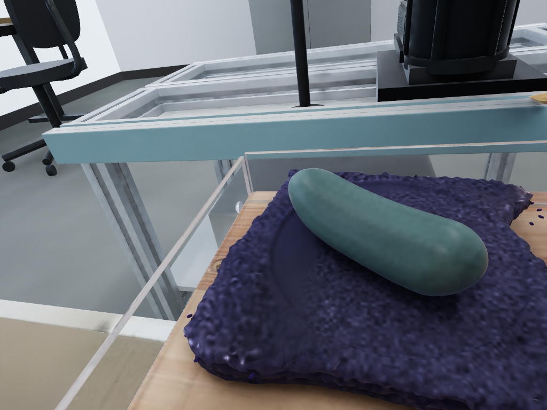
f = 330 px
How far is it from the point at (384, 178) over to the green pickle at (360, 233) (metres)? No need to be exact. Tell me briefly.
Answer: 0.06 m or so.
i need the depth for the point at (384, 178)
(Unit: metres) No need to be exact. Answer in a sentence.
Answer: I'd say 0.15 m.
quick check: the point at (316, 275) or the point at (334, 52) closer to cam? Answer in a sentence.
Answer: The point at (316, 275) is closest.
